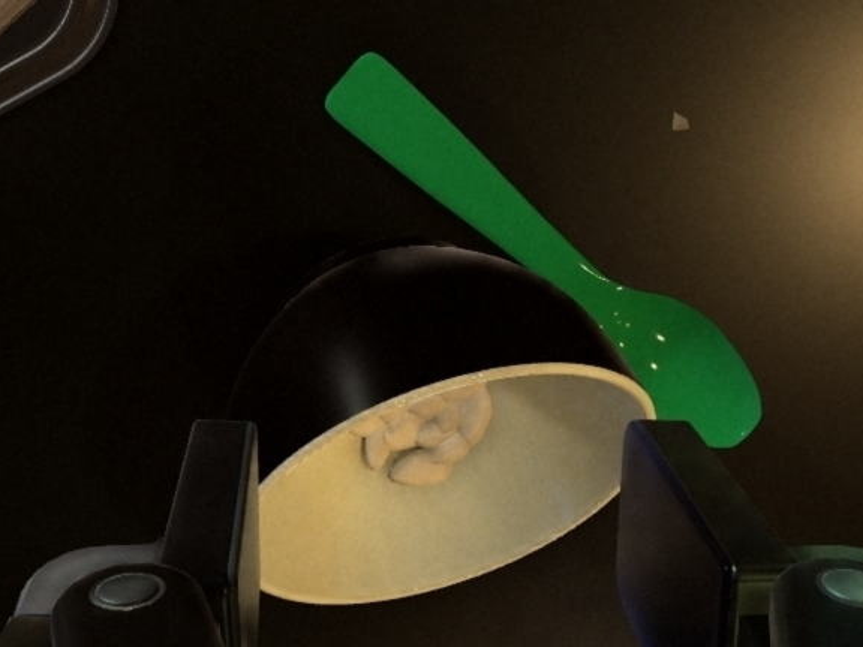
The TCP must translate sideways to align with the seed at <478, 406>, by 3.2 cm to the right.
The forward offset of the spot at pixel <570, 617> from the gripper's fingertips along the gripper's axis is 20.9 cm.
The horizontal offset in the image from the tool tip to the bowl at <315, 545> is 1.5 cm to the left.
